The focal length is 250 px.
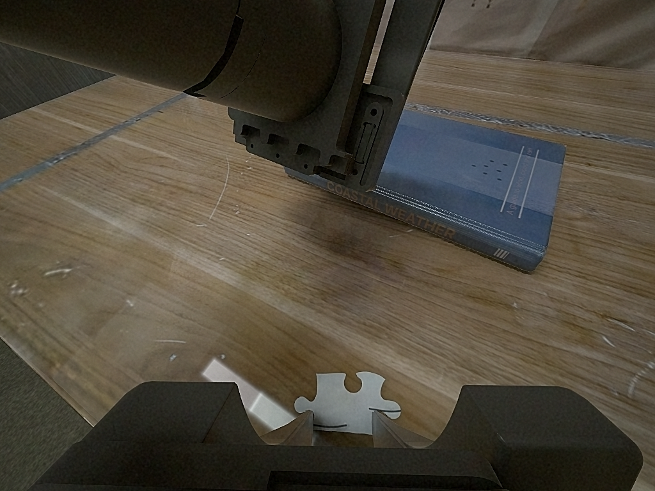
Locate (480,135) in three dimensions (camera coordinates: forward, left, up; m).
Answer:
(0.271, -0.169, 0.122)

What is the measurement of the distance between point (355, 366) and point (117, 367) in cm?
15.6

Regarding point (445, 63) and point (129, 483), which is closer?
point (129, 483)

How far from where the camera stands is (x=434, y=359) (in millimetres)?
156

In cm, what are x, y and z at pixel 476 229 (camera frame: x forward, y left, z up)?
(19.2, -11.7, 1.2)

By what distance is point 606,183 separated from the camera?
25.0 cm

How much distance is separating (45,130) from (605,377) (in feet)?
2.239

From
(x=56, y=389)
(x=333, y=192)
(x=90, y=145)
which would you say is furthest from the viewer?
(x=90, y=145)

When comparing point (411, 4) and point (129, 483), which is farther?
point (411, 4)

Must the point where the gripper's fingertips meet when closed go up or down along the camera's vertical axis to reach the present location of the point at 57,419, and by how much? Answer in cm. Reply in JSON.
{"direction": "down", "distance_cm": 53.0}

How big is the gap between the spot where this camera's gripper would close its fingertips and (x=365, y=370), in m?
0.030

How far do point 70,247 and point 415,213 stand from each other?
31.5 centimetres

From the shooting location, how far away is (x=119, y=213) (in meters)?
0.252

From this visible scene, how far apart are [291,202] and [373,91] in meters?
0.147

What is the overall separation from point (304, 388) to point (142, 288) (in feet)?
0.500

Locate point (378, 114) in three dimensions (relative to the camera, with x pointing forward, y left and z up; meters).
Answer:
(0.121, -0.025, 0.065)

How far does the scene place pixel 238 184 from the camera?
27.3cm

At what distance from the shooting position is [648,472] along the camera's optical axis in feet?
0.398

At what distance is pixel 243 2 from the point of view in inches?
2.49

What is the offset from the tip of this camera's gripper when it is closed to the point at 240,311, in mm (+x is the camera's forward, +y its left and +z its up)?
(45, 72, 47)

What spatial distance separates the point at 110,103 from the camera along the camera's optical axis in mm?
422

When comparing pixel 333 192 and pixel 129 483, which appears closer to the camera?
pixel 129 483

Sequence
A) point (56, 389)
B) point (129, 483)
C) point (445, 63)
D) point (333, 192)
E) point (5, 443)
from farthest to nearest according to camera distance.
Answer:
point (5, 443)
point (445, 63)
point (333, 192)
point (56, 389)
point (129, 483)

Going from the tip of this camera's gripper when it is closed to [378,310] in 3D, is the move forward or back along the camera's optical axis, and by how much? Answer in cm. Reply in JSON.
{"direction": "forward", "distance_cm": 4.2}

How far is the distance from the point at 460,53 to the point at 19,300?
74.8 centimetres

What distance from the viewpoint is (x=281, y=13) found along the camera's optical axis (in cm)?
7.4

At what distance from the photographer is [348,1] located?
10.0 cm
